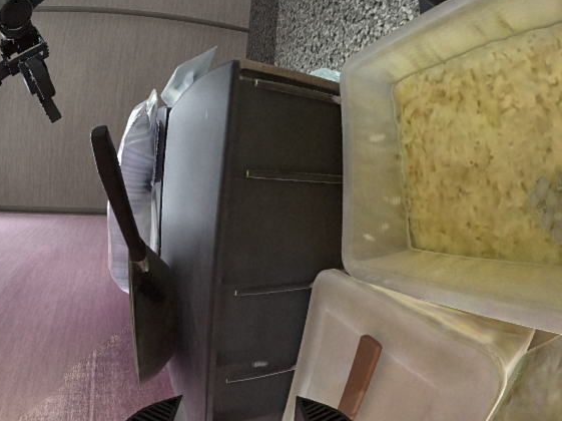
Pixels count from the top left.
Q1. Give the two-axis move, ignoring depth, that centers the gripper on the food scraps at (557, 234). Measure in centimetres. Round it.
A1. 20 cm right and 7 cm up.

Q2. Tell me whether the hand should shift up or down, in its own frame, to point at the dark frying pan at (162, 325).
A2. Down.

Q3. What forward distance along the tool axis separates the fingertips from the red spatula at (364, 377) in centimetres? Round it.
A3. 7 cm.

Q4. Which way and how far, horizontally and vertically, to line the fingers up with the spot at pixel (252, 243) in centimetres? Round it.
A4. 1 cm right and 5 cm up.

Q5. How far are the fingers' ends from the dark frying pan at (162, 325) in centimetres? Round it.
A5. 29 cm.

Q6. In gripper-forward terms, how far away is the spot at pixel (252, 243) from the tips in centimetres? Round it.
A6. 15 cm.

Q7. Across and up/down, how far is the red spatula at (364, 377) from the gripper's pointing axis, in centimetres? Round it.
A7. 9 cm right and 4 cm down.

